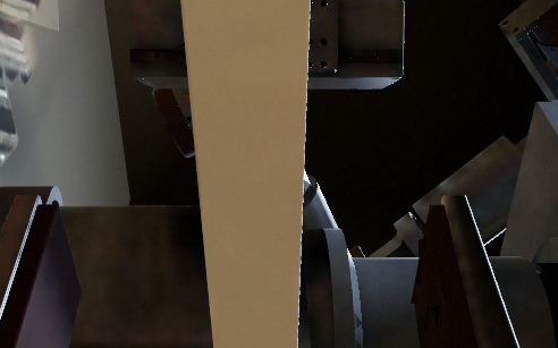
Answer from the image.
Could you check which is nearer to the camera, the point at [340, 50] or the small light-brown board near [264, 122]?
The small light-brown board near [264, 122]
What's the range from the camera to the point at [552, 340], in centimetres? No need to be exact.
38 centimetres
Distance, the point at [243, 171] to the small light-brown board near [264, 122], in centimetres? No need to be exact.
1 centimetre
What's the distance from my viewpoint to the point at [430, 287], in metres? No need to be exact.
0.11 metres
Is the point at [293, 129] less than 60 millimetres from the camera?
Nope
